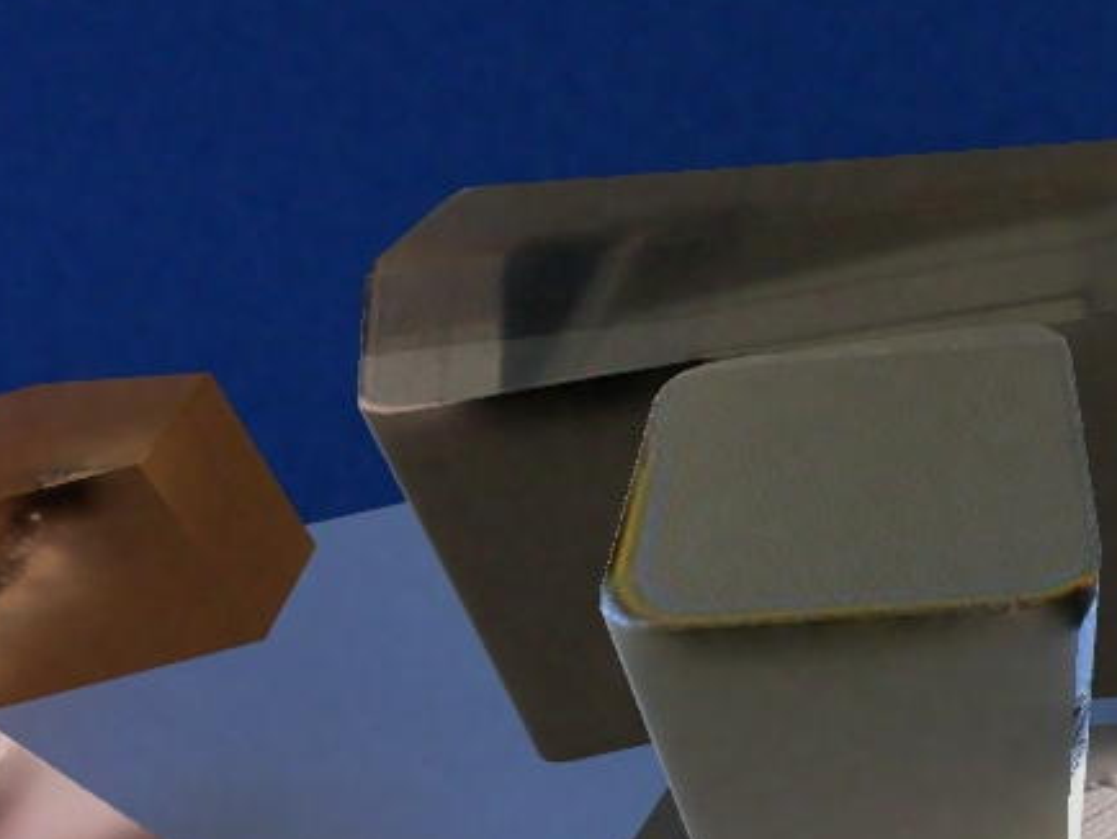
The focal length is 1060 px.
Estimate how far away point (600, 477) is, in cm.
39.9
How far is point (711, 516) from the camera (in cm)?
30.6
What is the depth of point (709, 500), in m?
0.312
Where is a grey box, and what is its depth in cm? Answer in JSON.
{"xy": [881, 773], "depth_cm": 31.2}
